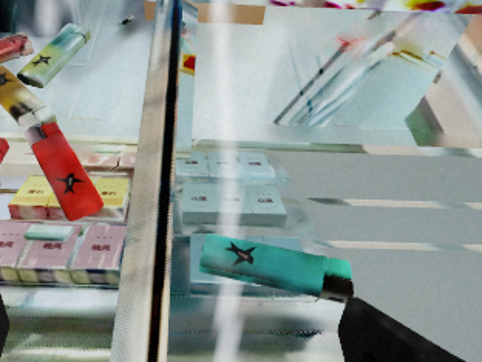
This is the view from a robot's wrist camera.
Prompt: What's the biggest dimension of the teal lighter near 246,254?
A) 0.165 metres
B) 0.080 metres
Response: B

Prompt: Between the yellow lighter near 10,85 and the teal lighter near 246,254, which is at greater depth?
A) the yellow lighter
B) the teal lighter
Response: A

